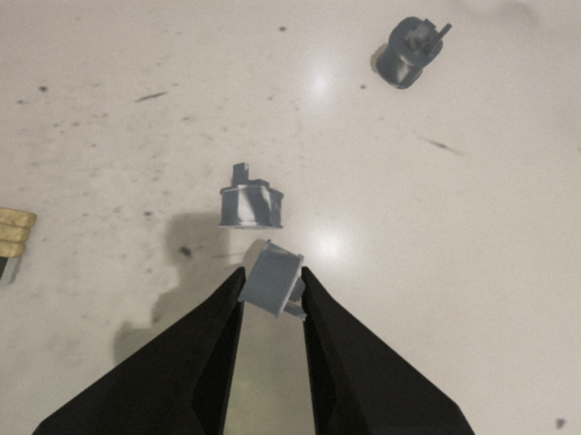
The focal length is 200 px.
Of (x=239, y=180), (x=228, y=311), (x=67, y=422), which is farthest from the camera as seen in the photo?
(x=239, y=180)

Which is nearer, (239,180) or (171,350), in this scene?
(171,350)

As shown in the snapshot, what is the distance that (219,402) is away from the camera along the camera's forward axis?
0.073m

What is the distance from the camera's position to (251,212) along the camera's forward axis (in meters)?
0.092

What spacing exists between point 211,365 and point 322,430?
47 mm

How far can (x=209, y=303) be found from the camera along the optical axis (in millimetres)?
70

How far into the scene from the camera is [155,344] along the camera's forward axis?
50 millimetres

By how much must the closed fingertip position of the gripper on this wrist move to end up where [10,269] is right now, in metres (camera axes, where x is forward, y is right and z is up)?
(0.003, -0.148, 0.002)

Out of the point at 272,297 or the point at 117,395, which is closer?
the point at 117,395

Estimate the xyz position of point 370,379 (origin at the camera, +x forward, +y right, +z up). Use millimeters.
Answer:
(42, 17, -34)

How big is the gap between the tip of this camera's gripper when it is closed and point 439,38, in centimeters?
16.3

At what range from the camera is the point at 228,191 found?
0.099 m

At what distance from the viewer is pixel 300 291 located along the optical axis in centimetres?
9.1

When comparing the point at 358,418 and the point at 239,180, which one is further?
the point at 239,180

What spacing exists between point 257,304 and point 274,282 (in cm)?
1.3

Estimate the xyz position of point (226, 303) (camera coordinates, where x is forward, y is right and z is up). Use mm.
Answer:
(73, -23, -31)

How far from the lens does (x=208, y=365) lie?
0.080 meters

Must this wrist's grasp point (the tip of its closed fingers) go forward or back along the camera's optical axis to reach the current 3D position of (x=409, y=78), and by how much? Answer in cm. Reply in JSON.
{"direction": "forward", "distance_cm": 2.4}

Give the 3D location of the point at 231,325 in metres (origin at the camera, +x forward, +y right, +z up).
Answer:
(0.089, -0.026, -0.049)

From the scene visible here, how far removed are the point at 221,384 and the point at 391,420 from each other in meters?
0.067

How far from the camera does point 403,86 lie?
0.458ft

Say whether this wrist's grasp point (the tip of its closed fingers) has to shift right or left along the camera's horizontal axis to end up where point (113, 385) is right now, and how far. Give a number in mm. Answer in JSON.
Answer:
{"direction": "left", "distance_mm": 26}

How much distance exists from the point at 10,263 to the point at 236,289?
138mm

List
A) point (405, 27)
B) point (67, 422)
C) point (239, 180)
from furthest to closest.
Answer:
point (405, 27) → point (239, 180) → point (67, 422)

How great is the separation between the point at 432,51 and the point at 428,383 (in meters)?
0.172

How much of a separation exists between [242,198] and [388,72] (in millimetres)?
134

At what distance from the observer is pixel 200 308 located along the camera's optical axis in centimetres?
6.6
